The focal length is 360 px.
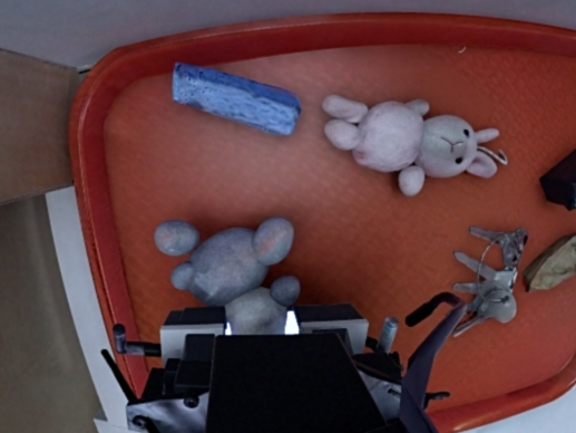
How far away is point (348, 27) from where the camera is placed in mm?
172

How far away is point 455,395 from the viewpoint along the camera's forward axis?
242 mm

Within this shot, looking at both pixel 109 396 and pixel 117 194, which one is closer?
pixel 117 194

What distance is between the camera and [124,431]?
26.3 cm

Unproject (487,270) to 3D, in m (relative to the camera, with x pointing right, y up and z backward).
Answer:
(0.135, -0.036, -0.212)

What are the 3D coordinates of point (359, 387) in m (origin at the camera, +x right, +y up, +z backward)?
(0.016, -0.036, -0.070)

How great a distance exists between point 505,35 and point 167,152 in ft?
0.73

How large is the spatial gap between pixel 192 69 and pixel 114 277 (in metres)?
0.14

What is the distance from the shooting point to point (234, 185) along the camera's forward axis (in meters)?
0.20

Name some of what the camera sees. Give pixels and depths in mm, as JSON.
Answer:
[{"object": "gray plush animal", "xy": [222, 263], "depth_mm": 153}, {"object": "blue sponge", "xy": [246, 102], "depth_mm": 166}, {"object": "pink plush rabbit", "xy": [418, 142], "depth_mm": 179}]

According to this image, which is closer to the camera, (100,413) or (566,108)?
(566,108)

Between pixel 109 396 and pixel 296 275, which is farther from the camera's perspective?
pixel 109 396

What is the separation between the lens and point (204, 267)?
0.15 m

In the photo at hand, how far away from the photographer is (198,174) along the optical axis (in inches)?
7.94

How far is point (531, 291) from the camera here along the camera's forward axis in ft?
0.73

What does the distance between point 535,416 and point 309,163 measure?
0.35m

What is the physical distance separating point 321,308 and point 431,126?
107 millimetres

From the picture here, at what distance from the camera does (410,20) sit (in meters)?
0.17
